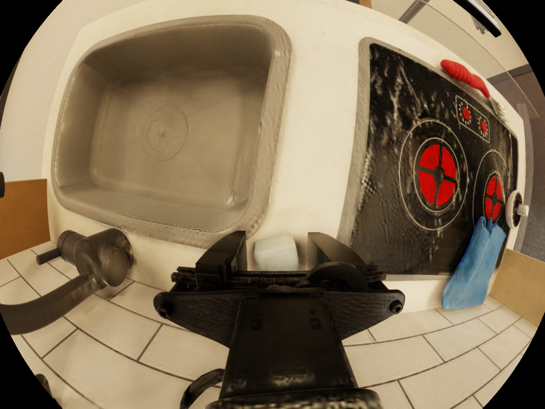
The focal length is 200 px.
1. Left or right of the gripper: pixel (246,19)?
Left.
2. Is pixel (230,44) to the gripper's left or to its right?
Left.
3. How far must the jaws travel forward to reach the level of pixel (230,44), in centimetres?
3 centimetres.
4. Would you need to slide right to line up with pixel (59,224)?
Nope.
